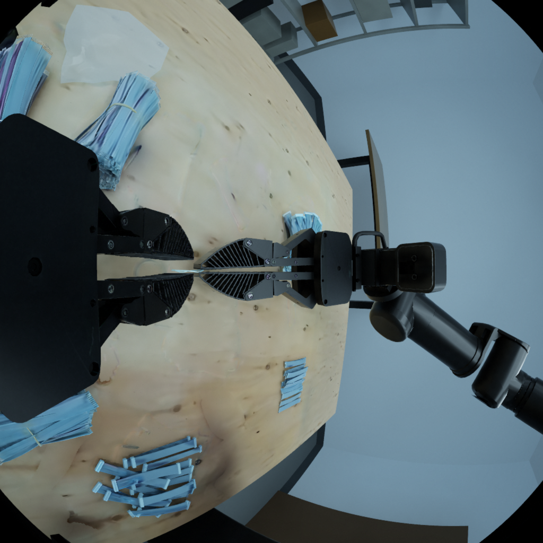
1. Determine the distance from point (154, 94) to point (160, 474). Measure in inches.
Roughly 14.1 in.
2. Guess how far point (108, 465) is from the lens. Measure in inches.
Roughly 5.3 in.
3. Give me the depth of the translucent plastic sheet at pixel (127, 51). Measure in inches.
Roughly 5.2 in.
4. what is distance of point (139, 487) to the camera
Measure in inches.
Roughly 5.9 in.
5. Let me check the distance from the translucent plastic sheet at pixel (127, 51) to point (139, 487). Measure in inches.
Roughly 16.4 in.
